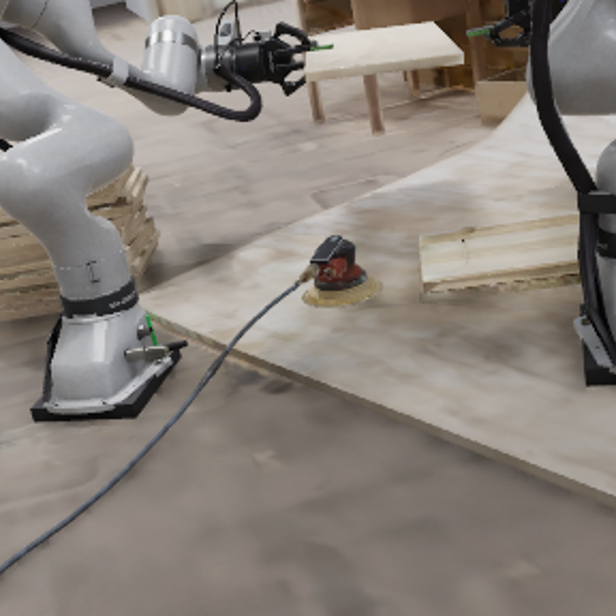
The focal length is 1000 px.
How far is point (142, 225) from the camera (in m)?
2.061
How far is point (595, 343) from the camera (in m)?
1.263
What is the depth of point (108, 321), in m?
1.495
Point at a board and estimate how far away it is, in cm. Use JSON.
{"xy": [413, 41], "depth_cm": 174.1}
